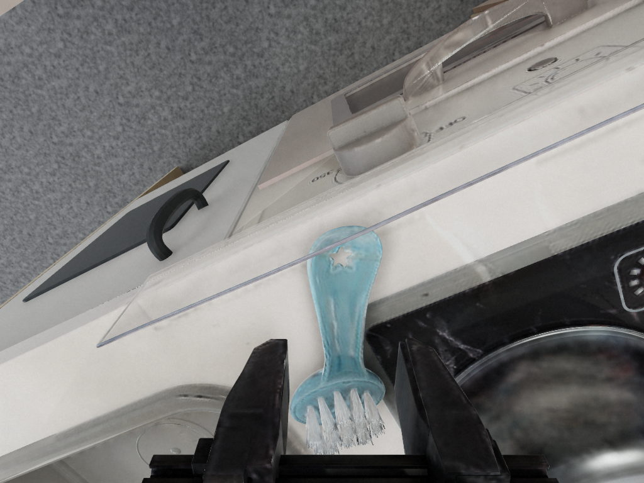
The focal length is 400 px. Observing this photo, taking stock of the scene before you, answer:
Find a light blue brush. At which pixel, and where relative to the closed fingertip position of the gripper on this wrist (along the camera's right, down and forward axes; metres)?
(324,407), offset (-0.006, 0.023, 0.020)

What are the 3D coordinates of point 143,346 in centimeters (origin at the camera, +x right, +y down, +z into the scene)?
(-7.8, 4.6, 17.7)

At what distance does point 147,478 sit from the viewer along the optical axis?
3.84 inches

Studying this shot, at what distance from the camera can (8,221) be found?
2.786ft

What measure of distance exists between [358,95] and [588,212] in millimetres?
314

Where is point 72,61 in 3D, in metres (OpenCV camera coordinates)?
(-0.443, -0.319, 0.714)

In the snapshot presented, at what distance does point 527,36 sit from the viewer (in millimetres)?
263

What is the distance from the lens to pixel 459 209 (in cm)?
14.8

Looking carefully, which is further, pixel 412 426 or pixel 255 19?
pixel 255 19

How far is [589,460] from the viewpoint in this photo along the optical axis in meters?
0.130

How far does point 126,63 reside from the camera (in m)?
0.715

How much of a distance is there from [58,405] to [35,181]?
790 mm

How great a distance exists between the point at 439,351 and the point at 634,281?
0.079m

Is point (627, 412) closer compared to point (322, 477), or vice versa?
point (322, 477)

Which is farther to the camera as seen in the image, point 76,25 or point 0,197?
point 0,197

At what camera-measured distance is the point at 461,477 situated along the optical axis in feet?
0.290

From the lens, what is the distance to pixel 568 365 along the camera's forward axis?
0.497 feet

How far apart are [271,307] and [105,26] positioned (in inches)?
29.26
